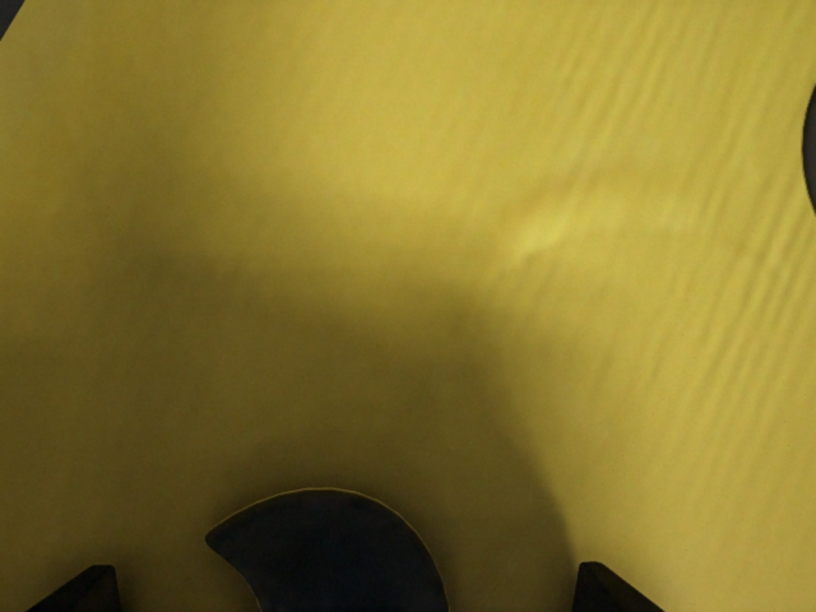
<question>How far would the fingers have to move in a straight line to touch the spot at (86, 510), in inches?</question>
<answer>1.6 inches</answer>
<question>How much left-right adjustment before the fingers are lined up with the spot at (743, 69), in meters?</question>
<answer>Right by 0.068 meters</answer>
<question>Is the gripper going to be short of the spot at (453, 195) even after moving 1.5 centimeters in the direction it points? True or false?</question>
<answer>True</answer>
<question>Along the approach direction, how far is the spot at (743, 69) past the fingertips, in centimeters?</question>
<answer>4.6 centimeters</answer>
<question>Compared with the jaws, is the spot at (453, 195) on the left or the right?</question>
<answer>Right</answer>
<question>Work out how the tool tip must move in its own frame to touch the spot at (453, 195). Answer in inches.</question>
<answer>Right by 0.7 inches, up by 2.0 inches, forward by 1.3 inches</answer>
